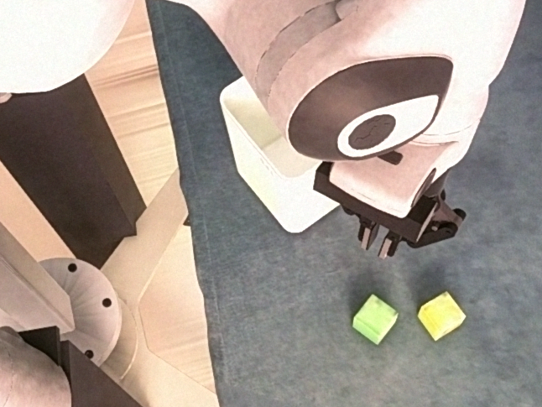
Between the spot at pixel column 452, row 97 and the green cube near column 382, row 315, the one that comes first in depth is the spot at pixel column 452, row 97.
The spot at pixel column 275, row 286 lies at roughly 35.7 inches from the camera.
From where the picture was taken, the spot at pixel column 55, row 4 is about 12.0 inches away.
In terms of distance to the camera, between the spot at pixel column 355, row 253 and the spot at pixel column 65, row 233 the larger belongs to the spot at pixel column 65, row 233.
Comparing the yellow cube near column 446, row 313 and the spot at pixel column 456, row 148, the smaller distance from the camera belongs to the spot at pixel column 456, row 148.
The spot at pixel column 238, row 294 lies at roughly 35.6 inches from the camera.
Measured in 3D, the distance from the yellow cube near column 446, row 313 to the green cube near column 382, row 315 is 2.8 inches.
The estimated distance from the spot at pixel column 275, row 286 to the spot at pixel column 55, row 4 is 24.9 inches.
